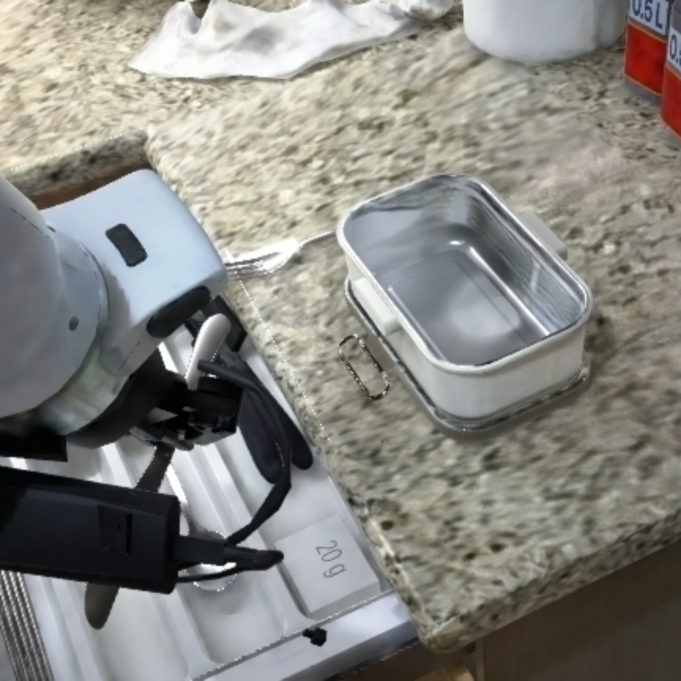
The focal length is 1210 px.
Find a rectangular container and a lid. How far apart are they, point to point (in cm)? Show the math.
Rectangular container: pixel (464, 316), depth ≈ 85.9 cm
Lid: pixel (383, 352), depth ≈ 83.6 cm
Gap across the image ≈ 6.2 cm
Depth gap = 85.9 − 83.6 = 2.3 cm
Distance = √(gap across the image² + depth gap²) = √(6.2² + 2.3²) = 6.6 cm
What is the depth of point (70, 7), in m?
1.238
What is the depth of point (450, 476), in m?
0.778
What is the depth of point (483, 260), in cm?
89.6
